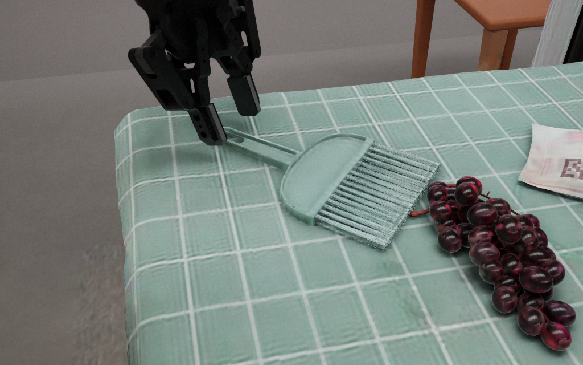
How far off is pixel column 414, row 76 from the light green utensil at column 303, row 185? 1374 mm
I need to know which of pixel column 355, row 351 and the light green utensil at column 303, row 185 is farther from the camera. The light green utensil at column 303, row 185
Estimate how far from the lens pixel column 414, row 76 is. 1789 mm
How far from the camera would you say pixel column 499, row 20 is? 1318 mm
